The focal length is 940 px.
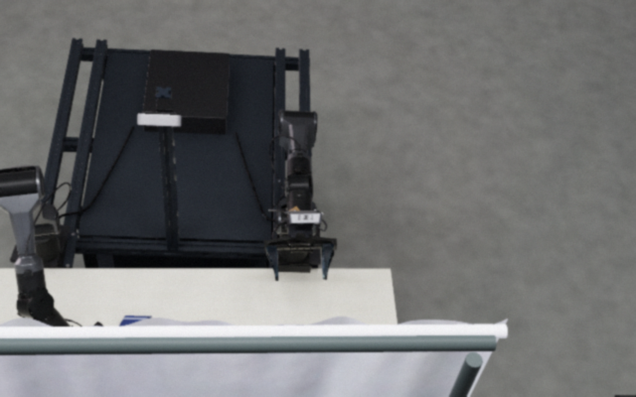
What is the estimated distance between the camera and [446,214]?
3.43m

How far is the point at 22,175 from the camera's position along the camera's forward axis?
6.355 ft

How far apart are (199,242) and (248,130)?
40.7 centimetres

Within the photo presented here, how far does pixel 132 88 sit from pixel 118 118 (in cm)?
12.2

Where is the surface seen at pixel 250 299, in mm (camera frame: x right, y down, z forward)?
(-163, 246, 2295)

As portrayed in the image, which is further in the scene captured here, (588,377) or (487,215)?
(487,215)

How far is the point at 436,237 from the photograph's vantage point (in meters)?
3.37

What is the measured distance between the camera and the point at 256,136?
105.03 inches

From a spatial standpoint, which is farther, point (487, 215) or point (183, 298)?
point (487, 215)

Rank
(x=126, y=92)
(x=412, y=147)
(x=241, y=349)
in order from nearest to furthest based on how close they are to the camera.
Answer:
(x=241, y=349) < (x=126, y=92) < (x=412, y=147)

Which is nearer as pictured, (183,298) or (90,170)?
(183,298)

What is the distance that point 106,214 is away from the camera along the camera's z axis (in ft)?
8.06

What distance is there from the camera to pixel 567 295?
10.703ft

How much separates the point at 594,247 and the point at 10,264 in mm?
2041

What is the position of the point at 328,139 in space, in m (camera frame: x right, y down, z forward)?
(0.040, -0.226, 3.610)

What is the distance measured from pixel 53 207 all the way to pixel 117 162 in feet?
1.30

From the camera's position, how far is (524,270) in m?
3.31

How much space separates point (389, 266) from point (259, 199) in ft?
2.88

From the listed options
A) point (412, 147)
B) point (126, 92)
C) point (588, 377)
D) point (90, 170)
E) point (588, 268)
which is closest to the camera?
point (90, 170)

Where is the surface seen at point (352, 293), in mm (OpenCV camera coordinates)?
(85, 235, 2330)

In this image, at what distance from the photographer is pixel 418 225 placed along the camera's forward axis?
11.131ft

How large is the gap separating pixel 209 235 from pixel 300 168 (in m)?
0.38

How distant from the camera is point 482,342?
1174 millimetres
